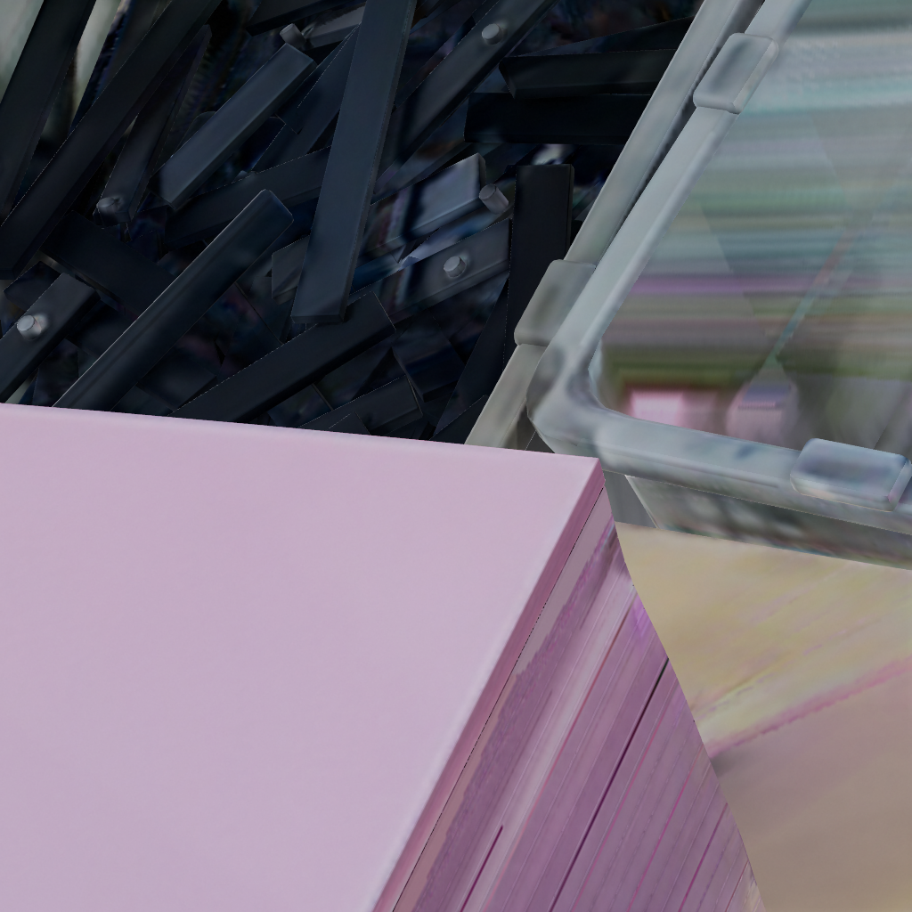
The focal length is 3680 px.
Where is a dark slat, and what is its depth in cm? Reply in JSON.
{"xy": [327, 290], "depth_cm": 126.0}
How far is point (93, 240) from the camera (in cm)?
132.5
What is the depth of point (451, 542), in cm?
76.1
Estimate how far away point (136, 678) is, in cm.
76.0
